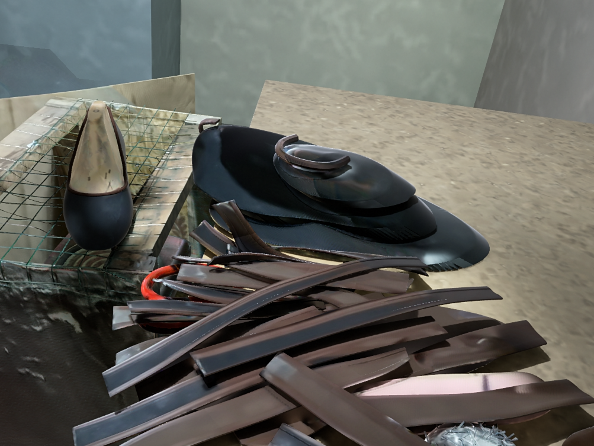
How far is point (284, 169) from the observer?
548 mm

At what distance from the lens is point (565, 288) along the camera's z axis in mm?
567

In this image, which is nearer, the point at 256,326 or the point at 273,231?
the point at 256,326

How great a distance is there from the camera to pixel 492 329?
1.525 ft

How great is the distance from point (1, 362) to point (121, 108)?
45.3cm

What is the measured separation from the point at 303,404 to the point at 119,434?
11.9 cm

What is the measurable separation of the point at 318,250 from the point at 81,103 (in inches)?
23.14

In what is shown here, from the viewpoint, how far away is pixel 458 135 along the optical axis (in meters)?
0.925

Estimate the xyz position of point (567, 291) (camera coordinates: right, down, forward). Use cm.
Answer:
(27.4, 7.0, 56.2)

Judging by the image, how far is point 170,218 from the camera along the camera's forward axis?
0.674m

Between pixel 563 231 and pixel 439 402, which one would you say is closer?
pixel 439 402

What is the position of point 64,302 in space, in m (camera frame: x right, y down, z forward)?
(-0.254, 0.087, 0.604)

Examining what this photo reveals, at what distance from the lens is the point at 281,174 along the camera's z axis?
550mm

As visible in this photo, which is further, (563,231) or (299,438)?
(563,231)

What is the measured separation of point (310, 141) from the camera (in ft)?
2.698

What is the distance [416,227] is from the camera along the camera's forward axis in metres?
0.570

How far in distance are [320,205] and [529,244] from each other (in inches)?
10.29
